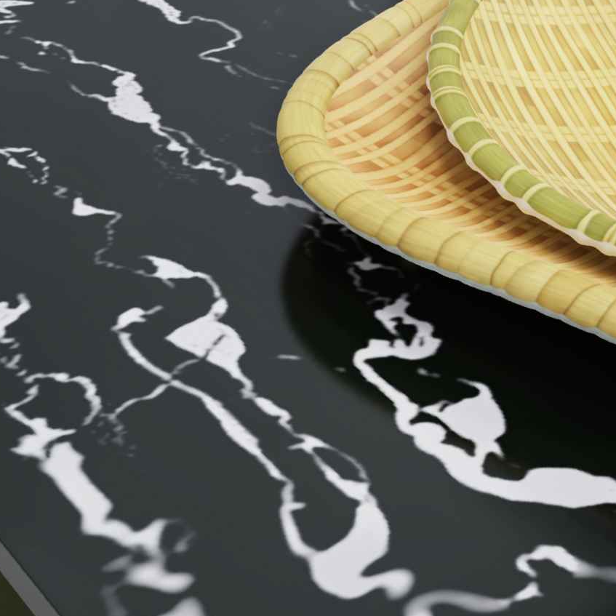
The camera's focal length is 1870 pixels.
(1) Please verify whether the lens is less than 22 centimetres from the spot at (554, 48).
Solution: nope
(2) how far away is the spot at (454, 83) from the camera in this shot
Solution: Looks like 44.2 centimetres.
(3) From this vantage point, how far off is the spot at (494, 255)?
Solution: Looks like 39.2 centimetres.
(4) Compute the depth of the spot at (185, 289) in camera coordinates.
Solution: The camera is 42.9 centimetres from the spot at (185, 289).
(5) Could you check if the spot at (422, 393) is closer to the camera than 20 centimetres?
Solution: nope
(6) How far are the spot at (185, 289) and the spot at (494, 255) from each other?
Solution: approx 7.7 centimetres
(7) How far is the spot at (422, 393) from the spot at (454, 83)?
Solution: My estimate is 8.5 centimetres.
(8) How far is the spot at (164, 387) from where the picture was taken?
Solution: I'd say 40.0 centimetres.
